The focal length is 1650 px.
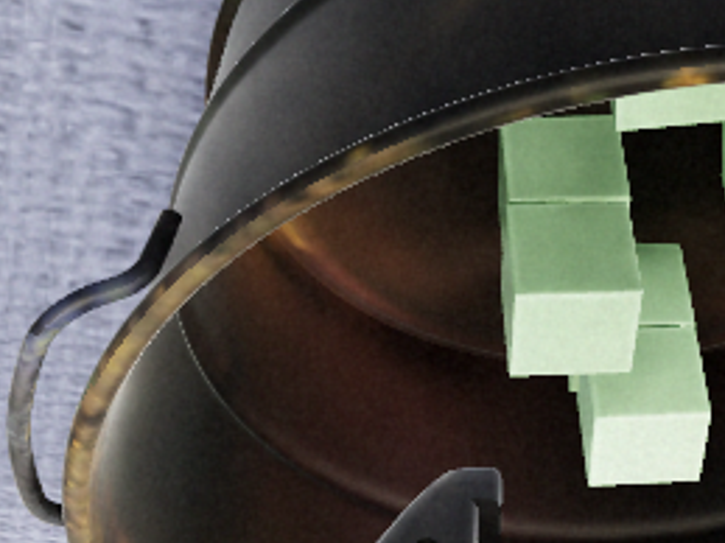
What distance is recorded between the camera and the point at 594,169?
0.886ft

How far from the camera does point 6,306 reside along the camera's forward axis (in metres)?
0.318

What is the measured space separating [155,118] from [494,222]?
63 mm

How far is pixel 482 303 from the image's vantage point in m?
0.315

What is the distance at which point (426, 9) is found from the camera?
7.59 inches

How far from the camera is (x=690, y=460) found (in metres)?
0.285

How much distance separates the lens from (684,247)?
30.4 centimetres

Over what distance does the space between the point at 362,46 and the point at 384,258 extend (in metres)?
0.113

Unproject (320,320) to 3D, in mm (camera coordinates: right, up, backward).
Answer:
(-8, -9, -309)

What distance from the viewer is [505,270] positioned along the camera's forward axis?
0.269 m

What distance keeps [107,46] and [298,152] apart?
93mm

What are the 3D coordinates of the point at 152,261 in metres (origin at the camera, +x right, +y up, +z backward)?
(-0.026, 0.001, -0.206)

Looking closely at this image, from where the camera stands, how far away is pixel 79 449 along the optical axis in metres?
0.206

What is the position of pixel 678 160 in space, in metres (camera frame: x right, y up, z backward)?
(0.055, 0.019, -0.288)

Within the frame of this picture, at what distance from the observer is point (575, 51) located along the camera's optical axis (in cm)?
17.3
